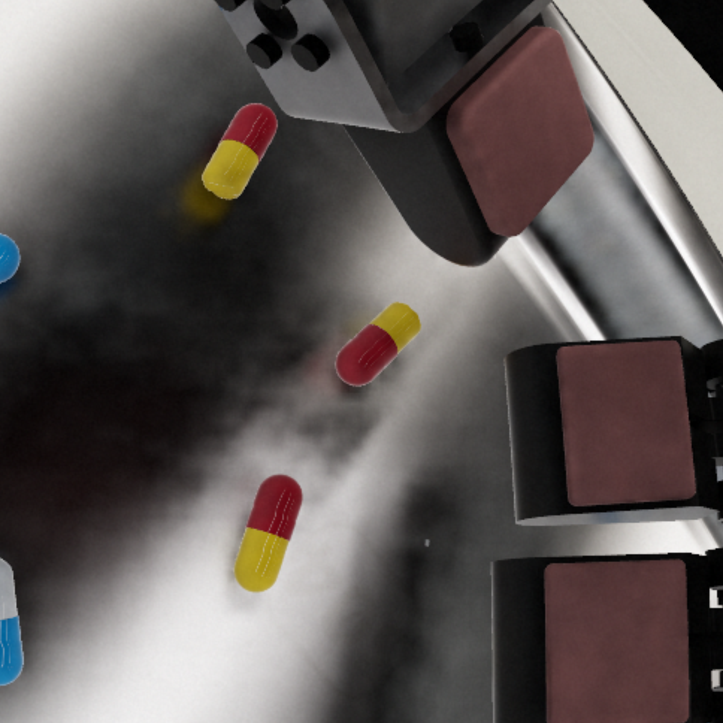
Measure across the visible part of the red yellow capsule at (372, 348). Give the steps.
Physical size ≈ 1.8 cm
Edge pixels: (340, 379), (414, 310)
Size in pixels = √((414 - 340)² + (379 - 310)²) = 101 px
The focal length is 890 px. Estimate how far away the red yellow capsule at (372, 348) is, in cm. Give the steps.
Depth = focal length × physical size / size in pixels = 890 × 1.8 / 101 = 15.9 cm
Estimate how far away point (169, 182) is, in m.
0.141
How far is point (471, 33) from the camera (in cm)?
9.4
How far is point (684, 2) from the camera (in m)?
0.252
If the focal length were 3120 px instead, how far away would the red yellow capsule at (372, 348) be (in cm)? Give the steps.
Depth = focal length × physical size / size in pixels = 3120 × 1.8 / 101 = 55.6 cm
